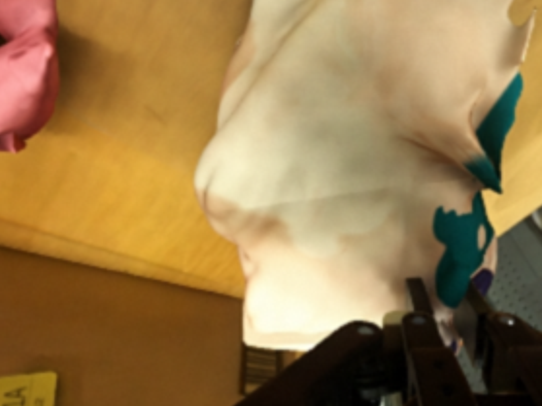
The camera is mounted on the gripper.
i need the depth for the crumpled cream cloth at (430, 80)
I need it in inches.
4.6 in
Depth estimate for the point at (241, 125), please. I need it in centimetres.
13.3 cm
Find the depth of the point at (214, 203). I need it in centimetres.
15.0 cm
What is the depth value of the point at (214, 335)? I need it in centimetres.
30.9 cm
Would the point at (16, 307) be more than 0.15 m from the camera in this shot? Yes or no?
yes
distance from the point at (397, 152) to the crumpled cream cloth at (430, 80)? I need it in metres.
0.029 m
